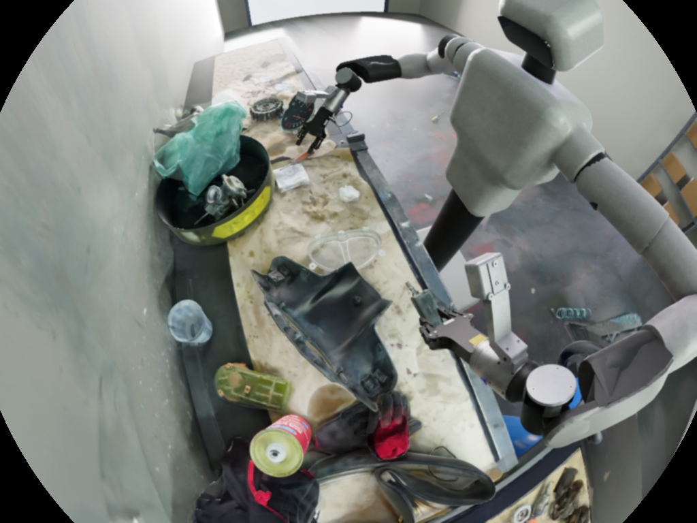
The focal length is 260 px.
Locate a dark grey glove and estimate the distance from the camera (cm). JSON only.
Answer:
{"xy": [339, 434], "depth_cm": 46.9}

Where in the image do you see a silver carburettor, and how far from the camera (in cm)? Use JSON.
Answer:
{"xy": [222, 203], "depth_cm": 62.7}

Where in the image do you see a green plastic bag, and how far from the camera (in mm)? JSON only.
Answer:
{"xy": [188, 140], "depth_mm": 653}

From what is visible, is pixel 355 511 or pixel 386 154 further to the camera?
pixel 386 154

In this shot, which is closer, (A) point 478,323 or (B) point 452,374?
(B) point 452,374

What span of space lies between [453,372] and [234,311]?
552 mm

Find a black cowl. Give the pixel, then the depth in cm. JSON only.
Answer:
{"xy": [339, 335], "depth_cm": 57.2}

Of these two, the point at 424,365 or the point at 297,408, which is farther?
the point at 424,365

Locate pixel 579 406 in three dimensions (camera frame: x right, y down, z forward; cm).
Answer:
(22.6, 14.2, 15.5)

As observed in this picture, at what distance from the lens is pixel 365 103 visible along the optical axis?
225.7 cm

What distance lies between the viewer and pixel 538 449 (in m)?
0.437

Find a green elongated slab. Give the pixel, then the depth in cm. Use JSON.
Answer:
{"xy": [267, 395], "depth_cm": 49.1}

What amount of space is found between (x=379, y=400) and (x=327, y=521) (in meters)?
0.336

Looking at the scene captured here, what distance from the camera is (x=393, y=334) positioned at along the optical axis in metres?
0.595

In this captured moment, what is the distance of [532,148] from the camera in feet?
1.123

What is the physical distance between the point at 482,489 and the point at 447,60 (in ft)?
3.295

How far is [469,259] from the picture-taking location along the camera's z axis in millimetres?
1563

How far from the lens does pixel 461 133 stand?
0.496 meters

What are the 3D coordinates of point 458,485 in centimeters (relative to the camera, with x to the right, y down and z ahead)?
(26.0, 53.0, 41.6)

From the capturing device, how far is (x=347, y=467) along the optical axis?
395mm

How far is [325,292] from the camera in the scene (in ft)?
1.989

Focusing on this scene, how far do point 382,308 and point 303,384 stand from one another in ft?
0.816

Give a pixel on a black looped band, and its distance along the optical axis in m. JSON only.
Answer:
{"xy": [485, 492], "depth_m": 0.350}
